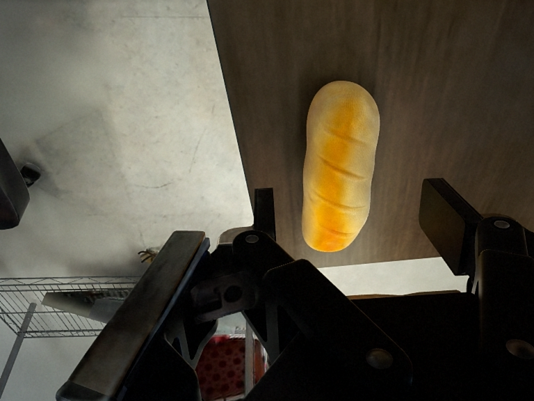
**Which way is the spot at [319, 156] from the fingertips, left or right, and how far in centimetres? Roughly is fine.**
left by 1 cm

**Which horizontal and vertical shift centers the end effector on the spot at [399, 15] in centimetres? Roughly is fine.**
right by 2 cm; up by 7 cm

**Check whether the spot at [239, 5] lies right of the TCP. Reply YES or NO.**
NO

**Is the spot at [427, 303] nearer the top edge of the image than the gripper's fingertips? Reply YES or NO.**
NO

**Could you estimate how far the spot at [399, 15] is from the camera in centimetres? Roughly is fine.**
approximately 15 cm

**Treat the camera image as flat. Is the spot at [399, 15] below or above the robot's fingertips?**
above

